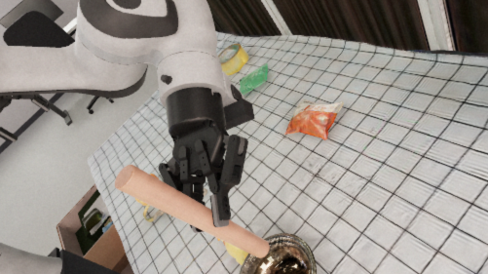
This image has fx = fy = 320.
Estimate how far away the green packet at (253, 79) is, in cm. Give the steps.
True span: about 9.6 cm
Endpoints: (239, 88), (267, 71)
Span in pixels = sqrt((267 - 239)^2 + (88 - 71)^2) = 33 px
Distance = focal length * true span / span in pixels = 320 * 9.6 / 33 = 93.1 cm
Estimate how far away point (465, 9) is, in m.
0.62
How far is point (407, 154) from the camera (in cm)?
52.3
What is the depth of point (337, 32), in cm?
91.6
